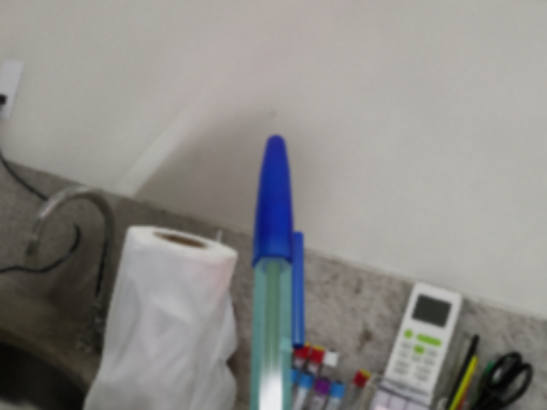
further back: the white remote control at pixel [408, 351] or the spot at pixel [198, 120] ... The spot at pixel [198, 120]
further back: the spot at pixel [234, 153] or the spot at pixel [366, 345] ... The spot at pixel [234, 153]
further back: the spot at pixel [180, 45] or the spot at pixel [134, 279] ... The spot at pixel [180, 45]
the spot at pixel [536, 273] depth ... 461 mm
